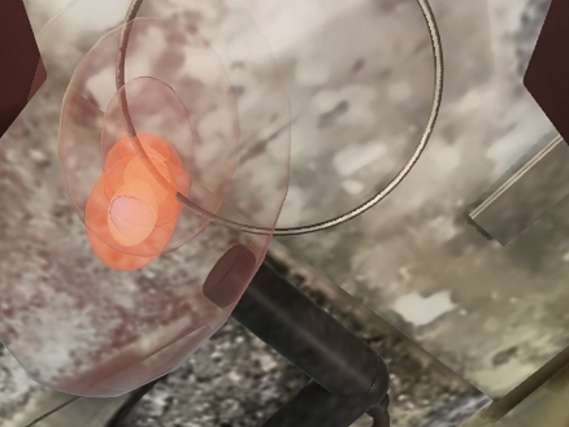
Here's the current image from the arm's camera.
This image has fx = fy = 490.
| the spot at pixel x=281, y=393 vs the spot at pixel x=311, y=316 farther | The spot at pixel x=281, y=393. |
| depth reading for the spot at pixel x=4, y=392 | 13.5 centimetres. |
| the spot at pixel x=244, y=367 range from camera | 13.1 centimetres. |
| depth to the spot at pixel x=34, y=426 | 12.4 centimetres. |
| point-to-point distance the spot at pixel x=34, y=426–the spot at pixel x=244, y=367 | 5.4 centimetres. |
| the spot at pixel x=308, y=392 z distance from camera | 12.3 centimetres. |
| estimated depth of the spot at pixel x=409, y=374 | 13.2 centimetres. |
